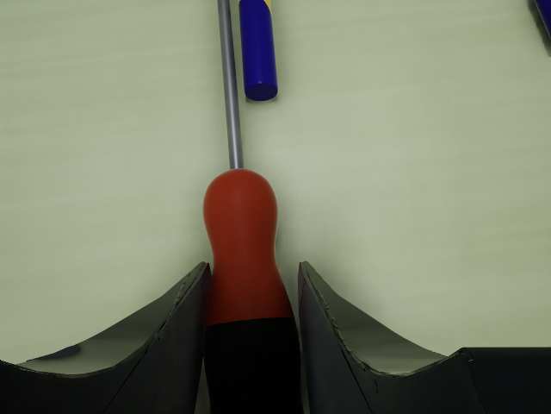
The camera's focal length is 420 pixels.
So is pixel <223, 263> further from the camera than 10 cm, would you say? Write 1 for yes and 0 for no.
1
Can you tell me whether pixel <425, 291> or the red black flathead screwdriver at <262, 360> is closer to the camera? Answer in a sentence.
The nearer one is the red black flathead screwdriver at <262, 360>.
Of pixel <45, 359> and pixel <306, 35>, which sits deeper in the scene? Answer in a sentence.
Pixel <306, 35> sits farther back.
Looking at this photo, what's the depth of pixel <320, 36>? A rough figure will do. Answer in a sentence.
That's 18 cm.
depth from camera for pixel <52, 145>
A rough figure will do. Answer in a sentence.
The depth is 17 cm.
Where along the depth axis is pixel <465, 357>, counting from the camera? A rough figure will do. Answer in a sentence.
I'd estimate 3 cm.
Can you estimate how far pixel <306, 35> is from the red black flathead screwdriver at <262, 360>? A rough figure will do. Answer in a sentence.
The distance is about 14 cm.
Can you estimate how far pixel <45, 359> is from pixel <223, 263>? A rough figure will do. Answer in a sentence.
They're about 7 cm apart.
